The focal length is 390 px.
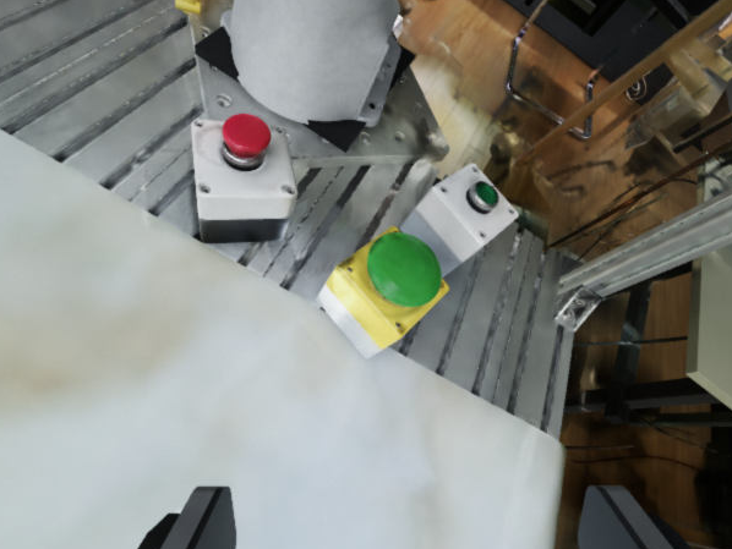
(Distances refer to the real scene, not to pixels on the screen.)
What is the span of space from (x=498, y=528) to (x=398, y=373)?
5.75 inches

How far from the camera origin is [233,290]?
0.315m

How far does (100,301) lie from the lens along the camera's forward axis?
278 millimetres

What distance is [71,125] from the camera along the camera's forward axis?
0.326m

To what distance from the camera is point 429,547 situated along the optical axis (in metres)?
0.285

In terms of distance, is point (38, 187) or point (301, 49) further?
point (301, 49)

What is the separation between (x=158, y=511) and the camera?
0.240 meters

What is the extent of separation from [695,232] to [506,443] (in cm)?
24.2

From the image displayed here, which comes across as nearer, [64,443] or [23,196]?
[64,443]

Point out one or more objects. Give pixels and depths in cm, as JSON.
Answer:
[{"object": "small white button box", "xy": [454, 203], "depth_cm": 34.3}, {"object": "red emergency stop button", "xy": [249, 155], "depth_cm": 27.5}, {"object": "green button box", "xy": [400, 263], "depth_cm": 27.3}]

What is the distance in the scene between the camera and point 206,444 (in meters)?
0.264

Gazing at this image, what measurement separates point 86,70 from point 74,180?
11.9cm

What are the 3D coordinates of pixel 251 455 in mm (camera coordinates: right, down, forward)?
(-80, 127, 270)

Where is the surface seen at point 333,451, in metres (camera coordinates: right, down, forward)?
(-0.024, 0.134, 0.290)

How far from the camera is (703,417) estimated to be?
1.141 metres

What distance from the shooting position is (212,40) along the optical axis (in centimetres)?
38.3

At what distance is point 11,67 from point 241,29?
0.621ft

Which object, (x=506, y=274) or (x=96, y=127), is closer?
(x=96, y=127)
